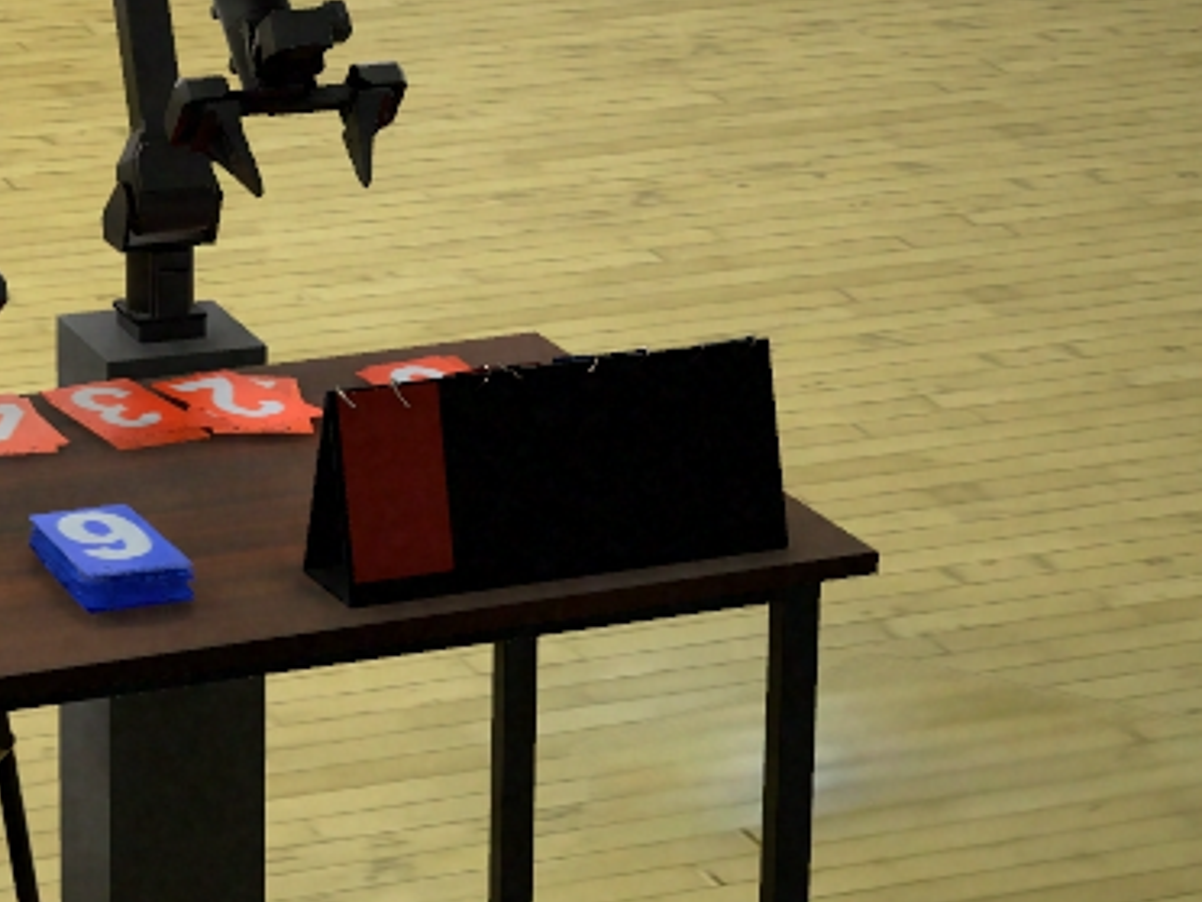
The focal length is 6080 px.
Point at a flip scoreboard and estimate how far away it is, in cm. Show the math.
Position in the image: (673, 434)
Endpoints: (310, 502), (778, 437)
Span in pixels = √((778 - 310)² + (502 - 437)²) = 472 px
Physical span ≈ 36.3 cm
Depth = focal length × physical span / span in pixels = 6080 × 36.3 / 472 = 467.6 cm
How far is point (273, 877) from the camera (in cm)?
595.4
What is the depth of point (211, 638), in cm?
439.0
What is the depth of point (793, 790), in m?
4.656
